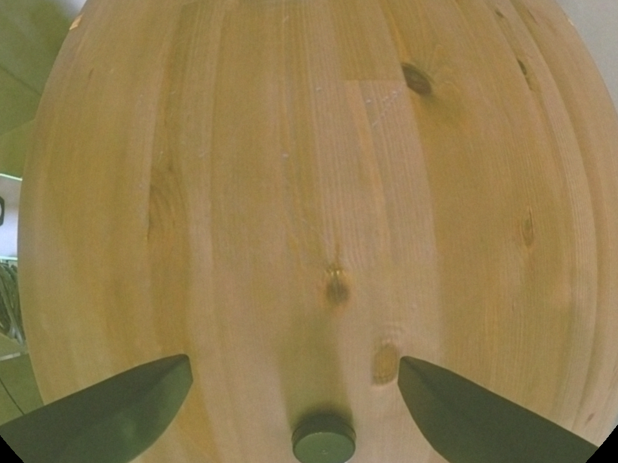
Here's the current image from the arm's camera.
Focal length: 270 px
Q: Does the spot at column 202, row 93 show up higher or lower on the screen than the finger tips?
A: higher
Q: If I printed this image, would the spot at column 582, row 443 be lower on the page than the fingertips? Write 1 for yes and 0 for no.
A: 1
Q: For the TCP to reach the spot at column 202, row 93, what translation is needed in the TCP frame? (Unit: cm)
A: left: 6.9, up: 14.6, forward: 8.6
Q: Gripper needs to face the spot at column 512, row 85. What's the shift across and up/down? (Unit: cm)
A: right: 19.0, up: 17.0
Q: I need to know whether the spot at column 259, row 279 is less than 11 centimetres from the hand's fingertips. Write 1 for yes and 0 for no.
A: 1
